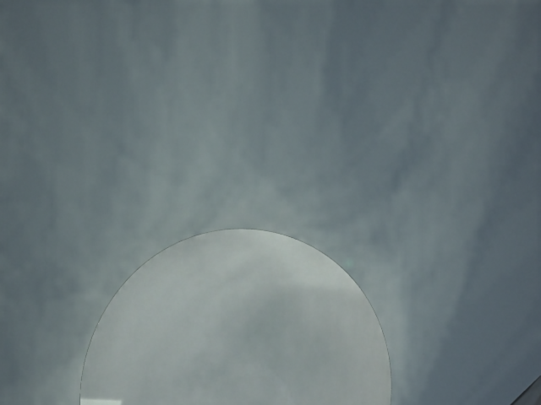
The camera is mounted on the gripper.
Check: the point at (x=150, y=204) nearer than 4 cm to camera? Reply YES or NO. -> NO.
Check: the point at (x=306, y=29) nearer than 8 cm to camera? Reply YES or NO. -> YES.
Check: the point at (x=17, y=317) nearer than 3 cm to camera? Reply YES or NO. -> NO.
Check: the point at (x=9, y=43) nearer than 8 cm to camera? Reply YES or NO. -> YES.
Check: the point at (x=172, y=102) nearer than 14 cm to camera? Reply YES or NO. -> YES.
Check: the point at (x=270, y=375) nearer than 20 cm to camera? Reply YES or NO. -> YES.
